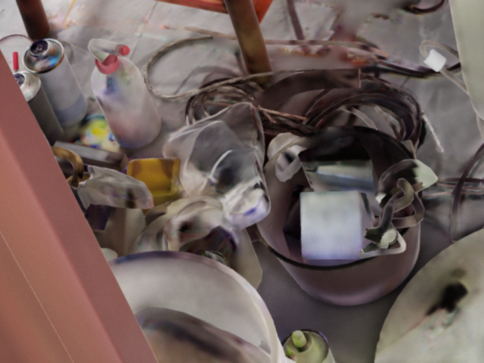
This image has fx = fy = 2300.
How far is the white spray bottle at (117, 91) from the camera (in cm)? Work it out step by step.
Physical span ≈ 7.0 cm
Edge pixels: (97, 101), (143, 81)
Apparent span = √((143 − 97)² + (101 − 81)²) = 50 px
Distance = focal length × physical span ÷ apparent span = 2300 × 7.0 ÷ 50 = 322.0 cm
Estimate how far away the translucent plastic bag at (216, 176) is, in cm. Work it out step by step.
Physical span ≈ 11.6 cm
Edge pixels: (186, 192), (264, 153)
Apparent span = √((264 − 186)² + (192 − 153)²) = 87 px
Distance = focal length × physical span ÷ apparent span = 2300 × 11.6 ÷ 87 = 306.7 cm
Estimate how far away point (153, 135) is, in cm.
327.5
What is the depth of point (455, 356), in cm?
289.7
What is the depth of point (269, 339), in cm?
267.2
